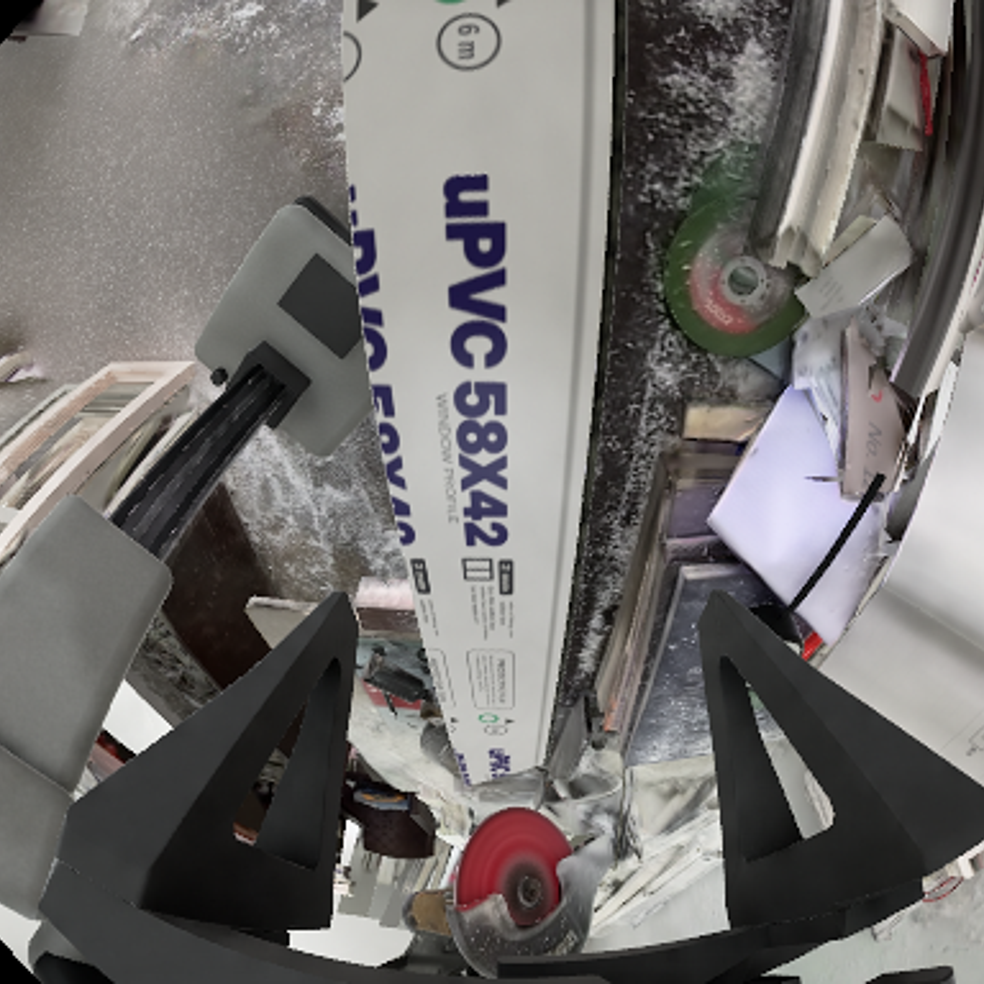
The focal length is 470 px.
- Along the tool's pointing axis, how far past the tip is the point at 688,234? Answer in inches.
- about 6.3 in
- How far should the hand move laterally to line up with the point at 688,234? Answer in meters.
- 0.079 m to the right
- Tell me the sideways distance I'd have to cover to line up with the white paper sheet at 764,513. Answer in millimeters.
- 132 mm to the right
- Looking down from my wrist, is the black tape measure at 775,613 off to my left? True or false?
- false
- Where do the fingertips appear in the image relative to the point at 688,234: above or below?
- below
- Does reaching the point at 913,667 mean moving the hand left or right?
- right
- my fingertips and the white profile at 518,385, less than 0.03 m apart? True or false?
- false
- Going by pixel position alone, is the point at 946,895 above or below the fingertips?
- below
